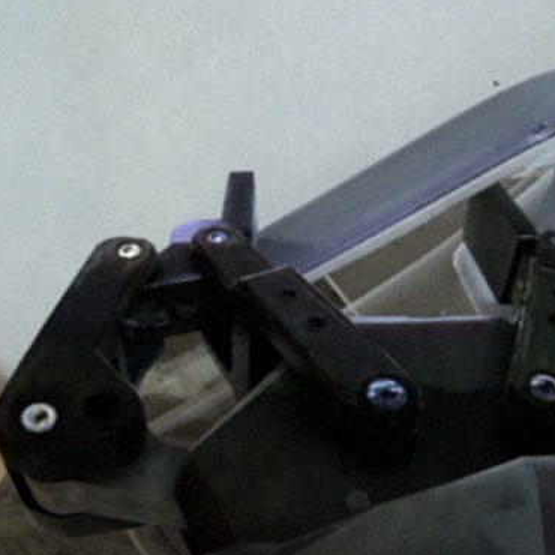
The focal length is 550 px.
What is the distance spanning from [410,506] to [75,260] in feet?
0.976

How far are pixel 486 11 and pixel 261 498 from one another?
0.247m

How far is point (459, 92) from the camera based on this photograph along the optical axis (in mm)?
250

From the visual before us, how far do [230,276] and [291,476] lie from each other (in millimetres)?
45

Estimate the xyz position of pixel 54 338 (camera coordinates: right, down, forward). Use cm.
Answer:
(-3.8, 1.1, 8.9)

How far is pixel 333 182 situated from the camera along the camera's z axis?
0.906 feet

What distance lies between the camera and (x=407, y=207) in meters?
0.138

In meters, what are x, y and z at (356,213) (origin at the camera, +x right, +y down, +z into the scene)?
(0.021, -0.017, 0.148)

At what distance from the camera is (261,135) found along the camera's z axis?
26.9 cm

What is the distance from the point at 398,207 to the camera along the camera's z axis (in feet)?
0.460

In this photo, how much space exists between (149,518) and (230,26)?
0.756 feet

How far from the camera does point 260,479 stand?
72mm

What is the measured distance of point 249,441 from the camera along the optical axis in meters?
0.077

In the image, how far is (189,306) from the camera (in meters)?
0.124

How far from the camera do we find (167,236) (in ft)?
0.978

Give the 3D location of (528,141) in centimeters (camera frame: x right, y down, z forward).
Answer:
(6.5, -3.3, 12.8)

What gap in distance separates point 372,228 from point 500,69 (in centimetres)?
15.9
